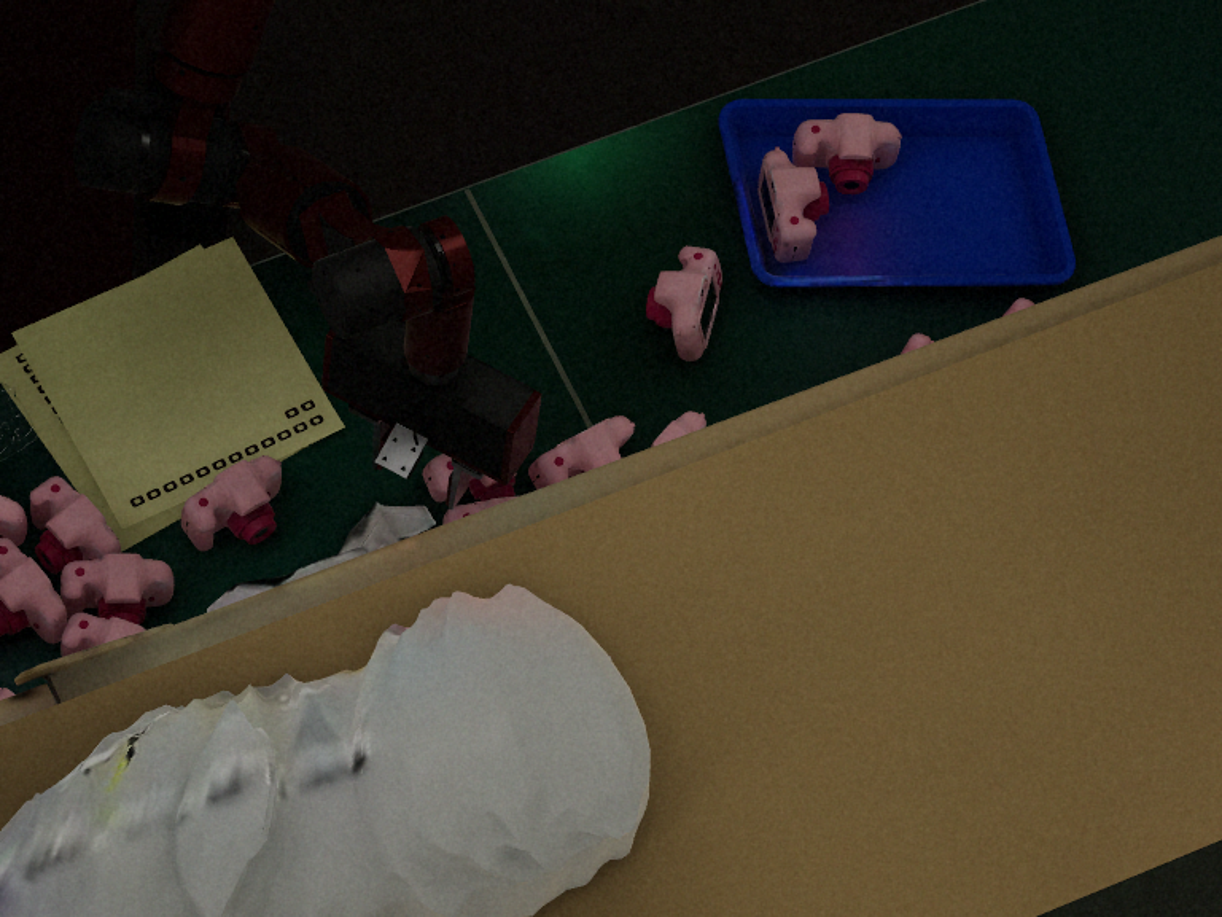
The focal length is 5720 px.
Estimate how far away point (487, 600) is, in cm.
383.5
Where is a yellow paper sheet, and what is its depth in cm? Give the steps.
Pixel: (129, 368)
Edges: (68, 431), (287, 329)
Apparent size = sqrt((287 - 68)^2 + (431 - 329)^2) = 242 px
True size: about 19.1 cm
Depth = focal length * true size / apparent size = 5720 * 19.1 / 242 = 451.5 cm
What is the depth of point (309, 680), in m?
3.84
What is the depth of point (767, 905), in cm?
380.8
